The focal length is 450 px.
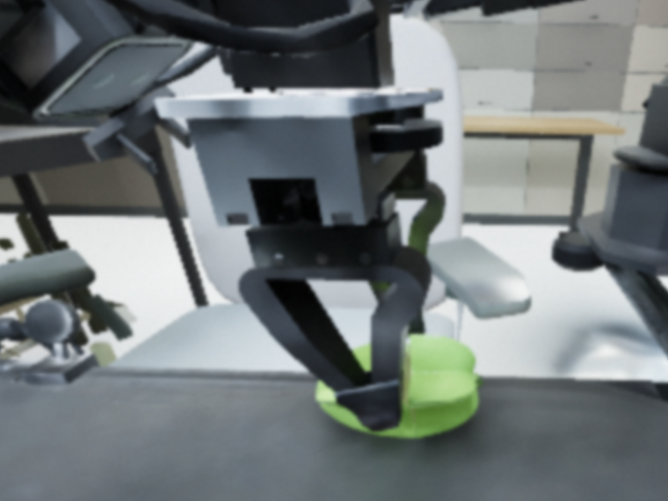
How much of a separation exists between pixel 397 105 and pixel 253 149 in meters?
0.038

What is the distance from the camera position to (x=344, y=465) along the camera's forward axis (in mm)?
190

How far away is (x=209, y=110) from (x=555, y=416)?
0.615 feet

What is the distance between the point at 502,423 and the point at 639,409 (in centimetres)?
7.3

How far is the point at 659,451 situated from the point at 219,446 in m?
0.204

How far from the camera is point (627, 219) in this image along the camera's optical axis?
347 millimetres

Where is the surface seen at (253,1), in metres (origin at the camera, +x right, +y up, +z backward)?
(-0.016, 0.067, -0.163)

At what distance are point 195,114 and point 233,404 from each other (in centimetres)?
17.3

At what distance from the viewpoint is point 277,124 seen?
0.109 m

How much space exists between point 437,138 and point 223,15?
0.076 m

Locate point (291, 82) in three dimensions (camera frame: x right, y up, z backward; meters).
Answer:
(-0.007, 0.048, -0.167)

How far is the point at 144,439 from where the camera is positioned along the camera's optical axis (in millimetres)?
233

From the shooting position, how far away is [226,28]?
0.100 meters

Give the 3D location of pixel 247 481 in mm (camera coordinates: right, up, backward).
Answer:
(-34, -99, -193)

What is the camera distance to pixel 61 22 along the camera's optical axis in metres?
0.178

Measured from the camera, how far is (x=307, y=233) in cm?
13.2

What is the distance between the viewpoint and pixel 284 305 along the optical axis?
0.467 feet

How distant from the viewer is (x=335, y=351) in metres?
0.156
